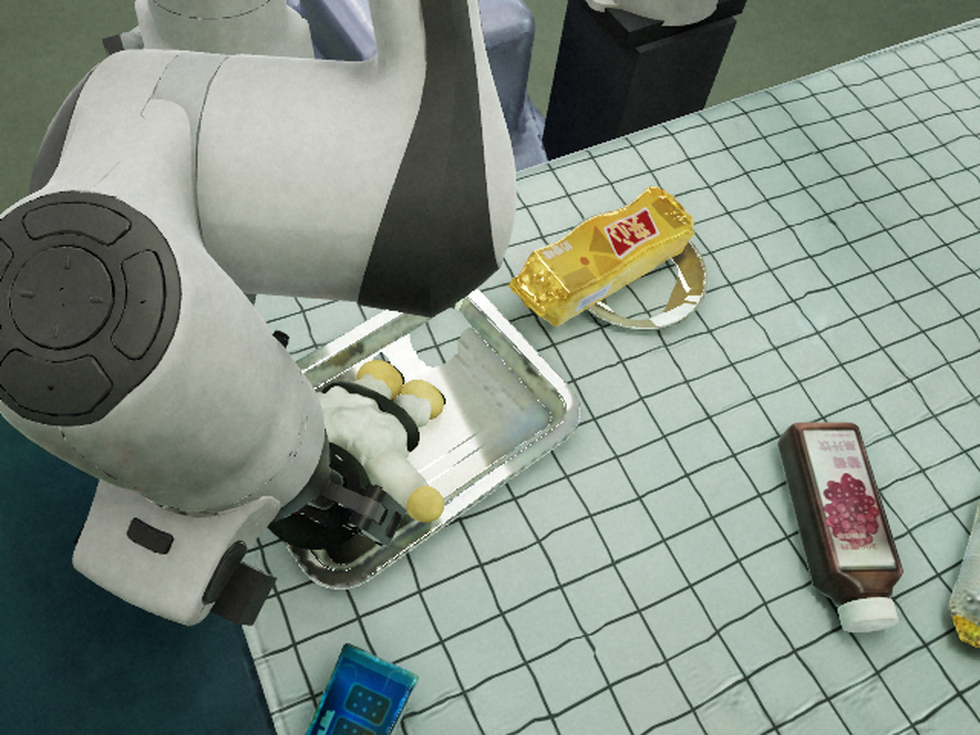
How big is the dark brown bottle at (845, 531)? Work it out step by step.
Real span ≈ 13.5 cm
Edges: (818, 422), (863, 598)
Span in pixels = √((863 − 818)² + (598 − 422)²) = 182 px
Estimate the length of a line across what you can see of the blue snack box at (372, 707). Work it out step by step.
Real span ≈ 5.1 cm
Edges: (324, 687), (400, 720)
Span in pixels = √((400 − 324)² + (720 − 687)²) = 83 px
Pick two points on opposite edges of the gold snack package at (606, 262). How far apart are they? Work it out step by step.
Real span ≈ 6.7 cm
Edges: (582, 222), (621, 287)
Span in pixels = √((621 − 582)² + (287 − 222)²) = 76 px
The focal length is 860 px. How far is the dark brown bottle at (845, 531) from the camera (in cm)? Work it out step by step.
Distance = focal length × real span ÷ span in pixels = 860 × 13.5 ÷ 182 = 63.8 cm
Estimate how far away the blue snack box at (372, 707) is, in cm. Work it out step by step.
Distance = focal length × real span ÷ span in pixels = 860 × 5.1 ÷ 83 = 52.8 cm
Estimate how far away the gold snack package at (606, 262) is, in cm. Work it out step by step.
Distance = focal length × real span ÷ span in pixels = 860 × 6.7 ÷ 76 = 75.8 cm
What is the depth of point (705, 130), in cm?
88.3
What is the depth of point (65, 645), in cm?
56.8
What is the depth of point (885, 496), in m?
0.679
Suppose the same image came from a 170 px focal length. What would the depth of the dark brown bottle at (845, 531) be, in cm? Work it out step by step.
Distance = focal length × real span ÷ span in pixels = 170 × 13.5 ÷ 182 = 12.6 cm
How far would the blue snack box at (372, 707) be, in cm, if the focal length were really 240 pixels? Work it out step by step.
Distance = focal length × real span ÷ span in pixels = 240 × 5.1 ÷ 83 = 14.7 cm
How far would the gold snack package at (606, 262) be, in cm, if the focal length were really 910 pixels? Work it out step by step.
Distance = focal length × real span ÷ span in pixels = 910 × 6.7 ÷ 76 = 80.2 cm
